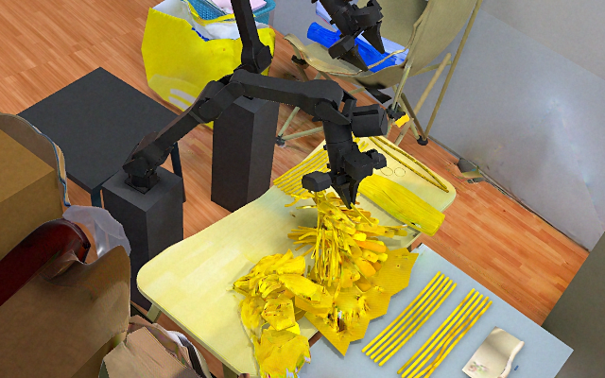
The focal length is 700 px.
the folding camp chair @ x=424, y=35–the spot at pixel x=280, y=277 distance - 3 feet.
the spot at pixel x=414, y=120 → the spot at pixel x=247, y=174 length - 2 feet.
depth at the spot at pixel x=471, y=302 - 5 feet.
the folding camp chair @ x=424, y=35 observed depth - 6 feet.
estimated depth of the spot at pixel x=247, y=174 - 7 feet.
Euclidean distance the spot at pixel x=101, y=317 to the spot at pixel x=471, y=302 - 3 feet.
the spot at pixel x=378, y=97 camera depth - 7 feet.
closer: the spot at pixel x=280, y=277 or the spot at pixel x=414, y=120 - The spot at pixel x=280, y=277.
